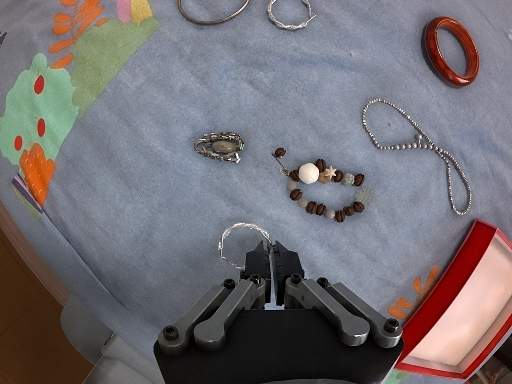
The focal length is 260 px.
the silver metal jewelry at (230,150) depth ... 21.6 cm
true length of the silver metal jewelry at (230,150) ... 4.1 cm
